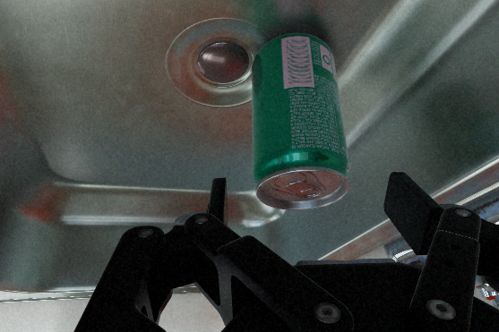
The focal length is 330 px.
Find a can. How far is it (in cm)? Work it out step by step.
Pixel: (280, 71)
Edge pixels: (298, 33), (301, 210)
Span in the image = sqrt((301 - 298)^2 + (210 - 33)^2) = 177 px
Real span: about 11.1 cm
Depth = focal length * real span / span in the image = 330 * 11.1 / 177 = 20.7 cm
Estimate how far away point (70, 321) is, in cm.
53.3
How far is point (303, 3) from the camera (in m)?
0.199
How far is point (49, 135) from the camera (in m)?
0.281
